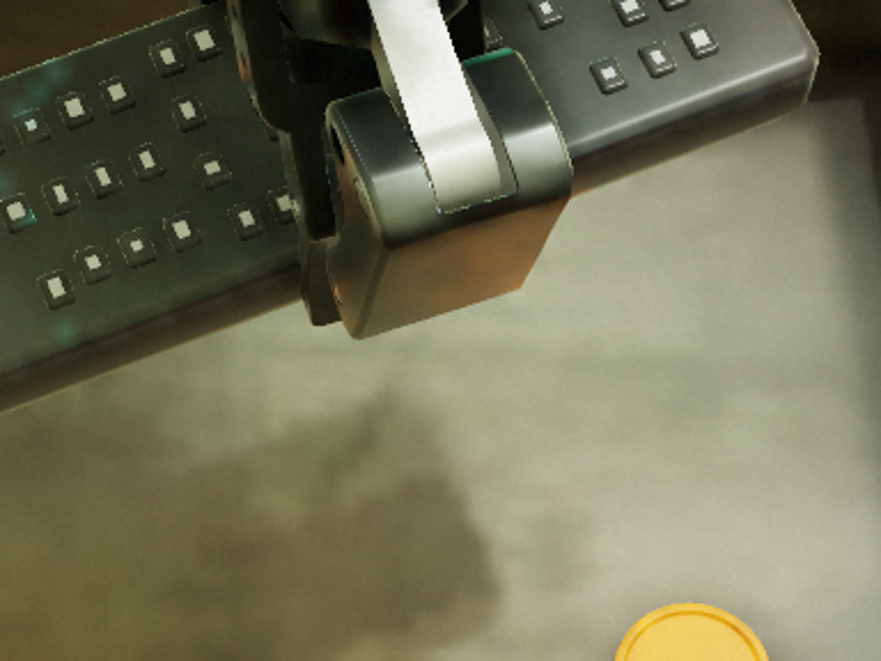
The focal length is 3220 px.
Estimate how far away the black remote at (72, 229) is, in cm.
54.4
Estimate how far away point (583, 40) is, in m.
0.530
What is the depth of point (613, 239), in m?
0.695
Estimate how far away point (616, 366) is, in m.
0.681
